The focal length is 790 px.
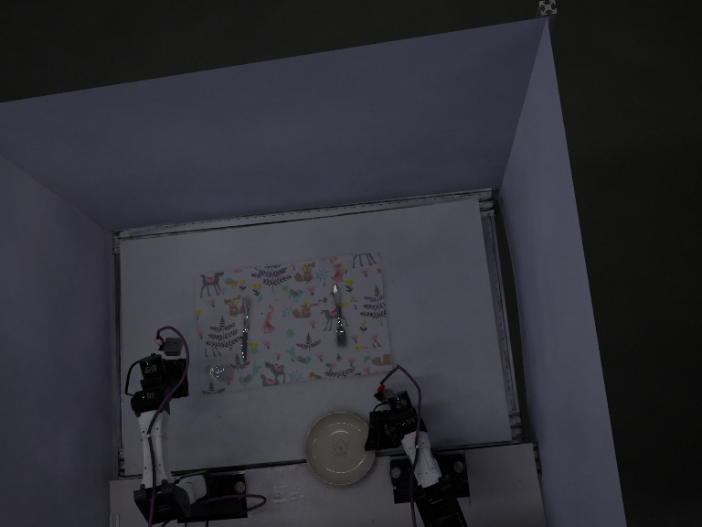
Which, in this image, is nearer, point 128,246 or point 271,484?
point 271,484

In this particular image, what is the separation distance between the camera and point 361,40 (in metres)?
3.348

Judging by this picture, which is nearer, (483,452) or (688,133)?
(483,452)

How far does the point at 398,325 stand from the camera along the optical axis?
7.493 ft

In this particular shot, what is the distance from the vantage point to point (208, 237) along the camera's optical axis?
7.887 feet

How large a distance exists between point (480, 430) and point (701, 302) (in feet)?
4.133

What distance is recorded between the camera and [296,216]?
7.889ft

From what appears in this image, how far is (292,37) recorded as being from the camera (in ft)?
11.102

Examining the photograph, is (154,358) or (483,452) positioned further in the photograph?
(483,452)

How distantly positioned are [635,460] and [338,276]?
1356 millimetres

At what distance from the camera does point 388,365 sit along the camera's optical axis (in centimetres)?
225.3

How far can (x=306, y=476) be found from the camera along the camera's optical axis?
7.249 ft

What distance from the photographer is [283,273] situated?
235.3cm

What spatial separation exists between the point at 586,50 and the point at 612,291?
100.2 cm

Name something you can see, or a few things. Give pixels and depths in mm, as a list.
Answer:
- white patterned cloth (275, 343): 2306 mm
- beige plate (329, 438): 2224 mm

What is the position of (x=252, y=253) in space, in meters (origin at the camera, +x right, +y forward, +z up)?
(-0.295, 2.378, 0.029)

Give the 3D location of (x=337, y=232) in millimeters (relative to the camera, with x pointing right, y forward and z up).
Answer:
(-40, 2367, 91)

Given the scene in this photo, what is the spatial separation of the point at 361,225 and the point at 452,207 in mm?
274
